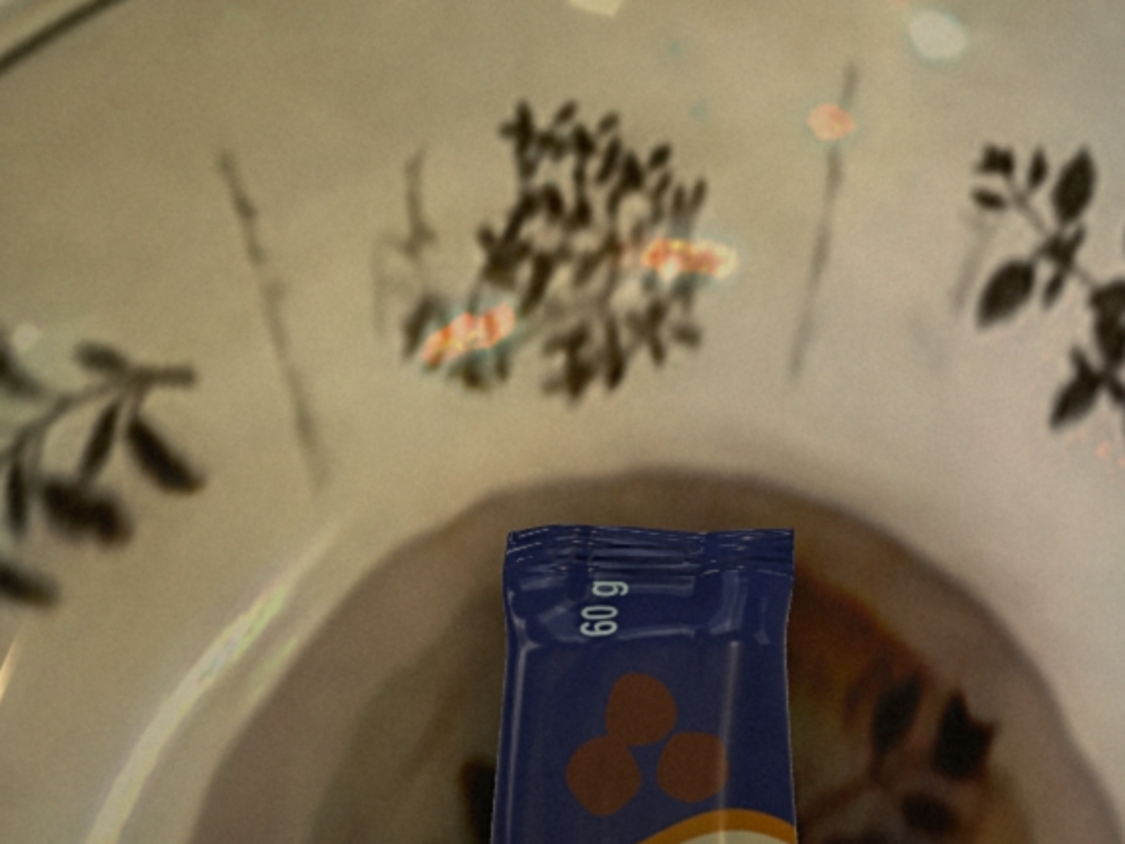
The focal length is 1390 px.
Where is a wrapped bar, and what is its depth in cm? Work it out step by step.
Location: (615, 772)
Edges: (495, 791), (793, 804)
Size in the image = √((793 − 495)² + (804 − 791)²) = 298 px
Physical size ≈ 4.0 cm
Distance = focal length × physical size ÷ size in the image = 1390 × 4.0 ÷ 298 = 18.7 cm
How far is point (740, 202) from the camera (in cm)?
25.4
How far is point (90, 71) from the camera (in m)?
0.221
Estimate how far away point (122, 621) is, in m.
0.222
